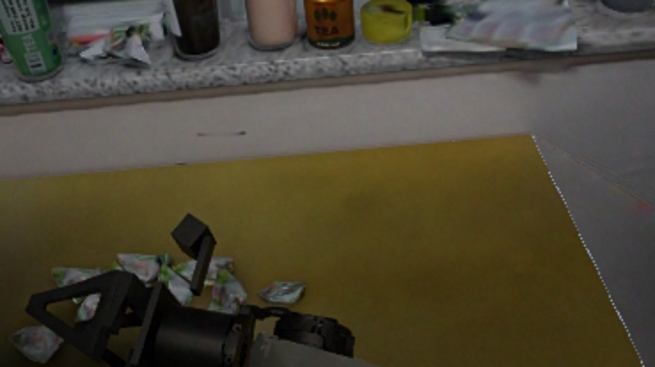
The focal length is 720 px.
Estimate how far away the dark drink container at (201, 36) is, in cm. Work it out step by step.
Actual span ≈ 6.8 cm
Opposite edges: (167, 16), (218, 7)
Span in the image = √((218 − 167)² + (16 − 7)²) = 52 px
Depth = focal length × actual span ÷ span in the image = 720 × 6.8 ÷ 52 = 94.2 cm
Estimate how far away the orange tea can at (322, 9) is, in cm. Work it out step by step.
Actual span ≈ 6.2 cm
Opposite edges: (305, 11), (352, 8)
Span in the image = √((352 − 305)² + (11 − 8)²) = 47 px
Depth = focal length × actual span ÷ span in the image = 720 × 6.2 ÷ 47 = 95.0 cm
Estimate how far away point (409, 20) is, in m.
0.960
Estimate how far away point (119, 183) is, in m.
1.045
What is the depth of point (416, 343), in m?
0.781
